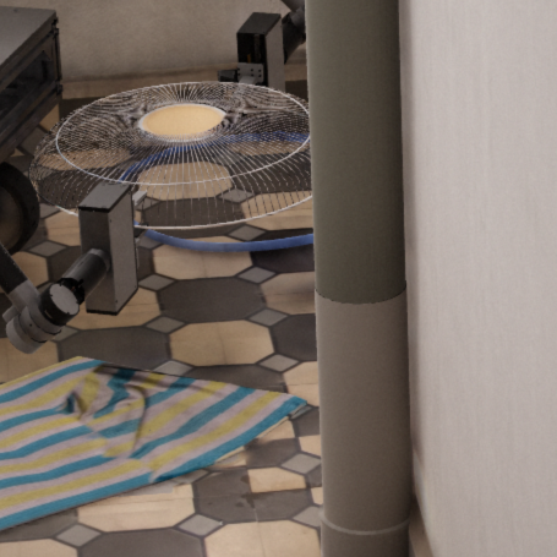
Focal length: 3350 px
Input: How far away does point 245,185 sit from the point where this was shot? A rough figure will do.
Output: 523 cm
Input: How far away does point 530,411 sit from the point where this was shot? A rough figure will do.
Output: 306 cm
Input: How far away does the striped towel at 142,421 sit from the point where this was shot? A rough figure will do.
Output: 449 cm
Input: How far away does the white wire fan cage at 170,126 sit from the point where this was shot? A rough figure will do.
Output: 463 cm
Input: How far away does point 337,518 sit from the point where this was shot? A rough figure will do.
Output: 401 cm
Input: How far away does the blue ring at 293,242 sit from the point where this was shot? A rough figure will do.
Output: 499 cm
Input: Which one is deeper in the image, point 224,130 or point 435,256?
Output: point 224,130
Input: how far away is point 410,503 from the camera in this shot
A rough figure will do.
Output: 403 cm
